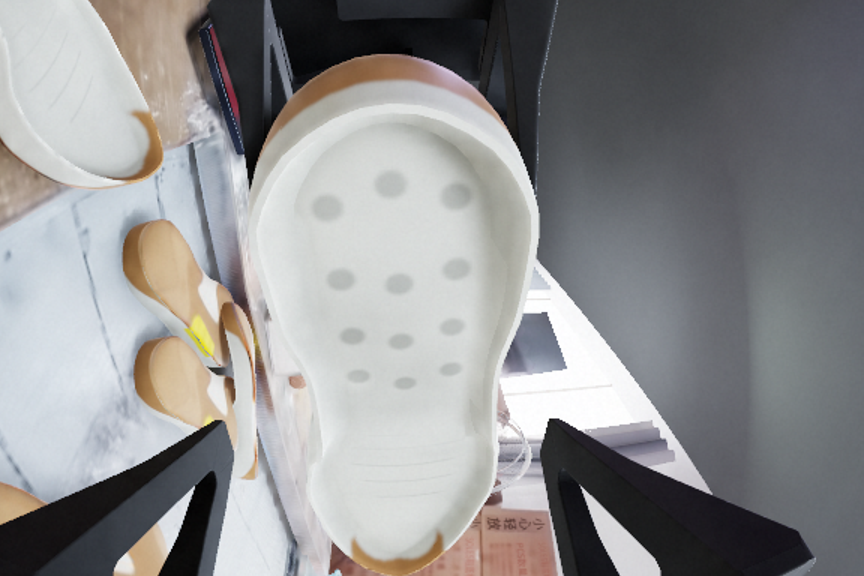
Query: Relative to the gripper, how far over to the left or right is the shoe sole at <57, 114>?
(a) 17.5 cm right
(b) 17.5 cm left
Result: b
Query: find the forward offset of the shoe sole at <57, 114> from the fingertips along the approach axis
(a) 11.0 cm
(b) 7.2 cm
(c) 16.9 cm
(d) 4.7 cm
Result: a
Query: In the tool frame, what's the up-or-down component of the offset to the shoe sole at <57, 114> from the tool axis?
(a) 10.4 cm up
(b) 10.4 cm down
Result: a
Query: Tell me how to nudge the arm so it's aiming right at the surface at <444, 527>.
(a) 3.4 cm right, then 13.7 cm down
(b) 3.4 cm left, then 13.7 cm up
(c) 3.4 cm right, then 13.7 cm up
(d) 3.4 cm left, then 13.7 cm down
Result: a
Query: How much should the claw move across and up or down to aim at the surface at <276, 102>?
(a) 3.9 cm left, then 8.8 cm up
(b) 3.9 cm left, then 8.8 cm down
(c) 3.9 cm right, then 8.8 cm up
(d) 3.9 cm right, then 8.8 cm down
Result: a
Query: How far does the TCP still need to travel forward to reach the level of the surface at <444, 527>?
(a) 10.0 cm
(b) 6.8 cm
Result: b
Query: tcp to the surface at <276, 102> along the approach axis, how far
(a) 7.3 cm
(b) 4.3 cm
Result: a
